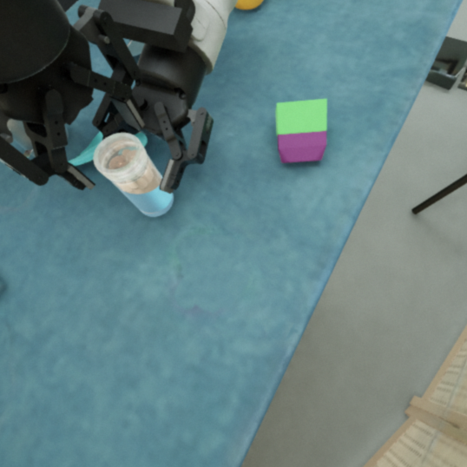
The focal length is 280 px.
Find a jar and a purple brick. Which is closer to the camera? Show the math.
Jar: pixel (147, 192), depth ≈ 33.7 cm
Purple brick: pixel (312, 142), depth ≈ 37.1 cm
Compare the depths: 33.7 < 37.1
Closer to the camera: jar
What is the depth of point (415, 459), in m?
0.73
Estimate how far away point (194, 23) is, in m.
0.30
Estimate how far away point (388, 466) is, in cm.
78.2
